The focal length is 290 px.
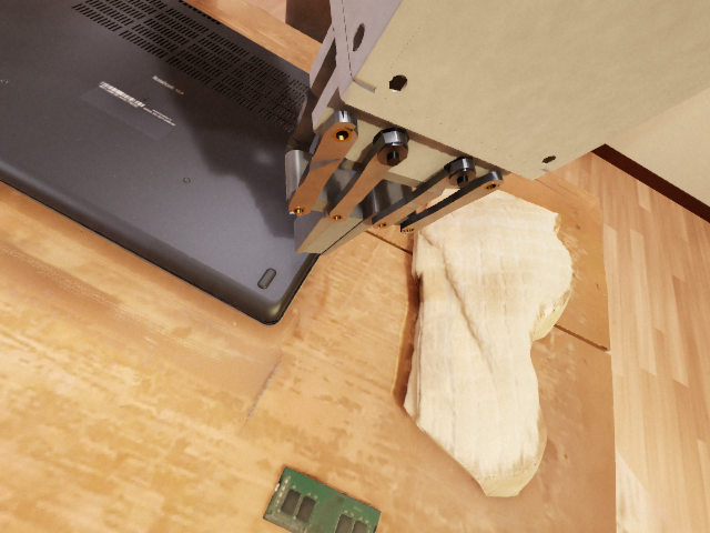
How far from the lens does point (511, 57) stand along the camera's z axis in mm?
65

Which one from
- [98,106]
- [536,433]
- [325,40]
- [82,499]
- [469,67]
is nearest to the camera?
[469,67]

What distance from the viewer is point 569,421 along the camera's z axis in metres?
0.258

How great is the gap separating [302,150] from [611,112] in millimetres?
112

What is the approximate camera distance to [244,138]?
0.831 ft

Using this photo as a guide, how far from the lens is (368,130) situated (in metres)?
0.093

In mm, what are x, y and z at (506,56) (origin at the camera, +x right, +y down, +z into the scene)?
(34, -47, 65)

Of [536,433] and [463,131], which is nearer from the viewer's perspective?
[463,131]

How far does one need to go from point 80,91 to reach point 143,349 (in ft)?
0.689

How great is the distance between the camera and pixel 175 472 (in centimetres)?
17.3

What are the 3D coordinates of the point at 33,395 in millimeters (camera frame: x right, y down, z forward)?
(-189, 76, 170)

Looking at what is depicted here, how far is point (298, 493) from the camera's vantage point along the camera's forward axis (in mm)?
183

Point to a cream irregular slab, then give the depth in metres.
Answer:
(515, 281), 0.243 metres

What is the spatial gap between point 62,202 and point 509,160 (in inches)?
10.50

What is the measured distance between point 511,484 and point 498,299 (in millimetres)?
130

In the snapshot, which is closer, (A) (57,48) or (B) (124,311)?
(B) (124,311)

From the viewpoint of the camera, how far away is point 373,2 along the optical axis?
6.1 cm

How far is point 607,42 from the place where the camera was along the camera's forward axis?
0.210 feet
